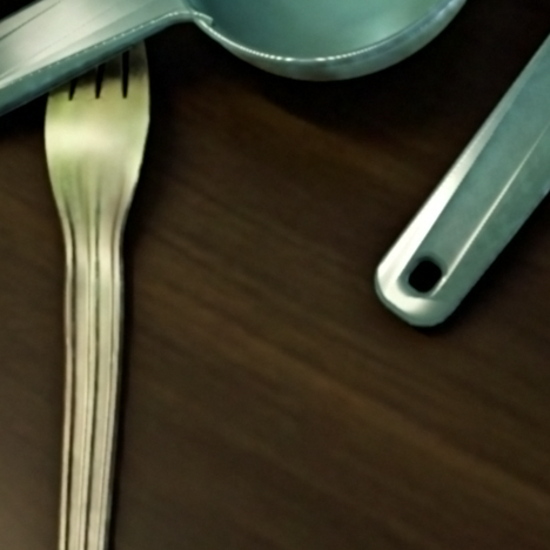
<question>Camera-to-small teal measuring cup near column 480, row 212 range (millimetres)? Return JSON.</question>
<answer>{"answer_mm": 306}</answer>
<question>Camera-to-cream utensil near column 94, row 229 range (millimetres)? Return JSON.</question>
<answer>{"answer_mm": 316}</answer>
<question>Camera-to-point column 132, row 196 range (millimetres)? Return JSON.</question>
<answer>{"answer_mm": 316}</answer>
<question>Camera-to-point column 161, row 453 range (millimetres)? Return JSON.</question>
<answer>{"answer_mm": 303}</answer>
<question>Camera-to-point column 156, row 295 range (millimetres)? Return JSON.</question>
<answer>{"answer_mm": 317}</answer>
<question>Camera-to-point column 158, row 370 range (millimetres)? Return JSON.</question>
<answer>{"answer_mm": 310}</answer>
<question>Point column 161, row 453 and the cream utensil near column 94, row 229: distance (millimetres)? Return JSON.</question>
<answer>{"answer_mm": 57}</answer>
